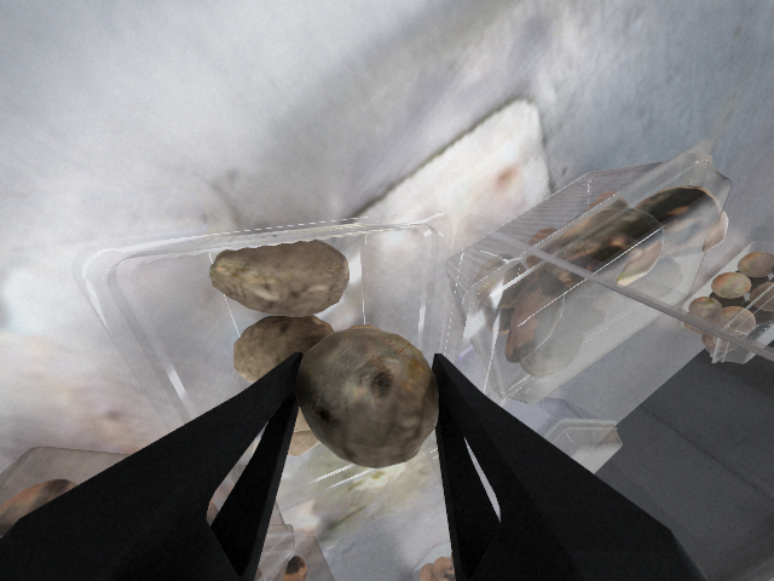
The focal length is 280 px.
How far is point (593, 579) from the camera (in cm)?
3.5
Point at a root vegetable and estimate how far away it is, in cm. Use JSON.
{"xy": [371, 400], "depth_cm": 8.0}
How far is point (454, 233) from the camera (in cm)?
18.0
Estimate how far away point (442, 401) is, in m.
0.101
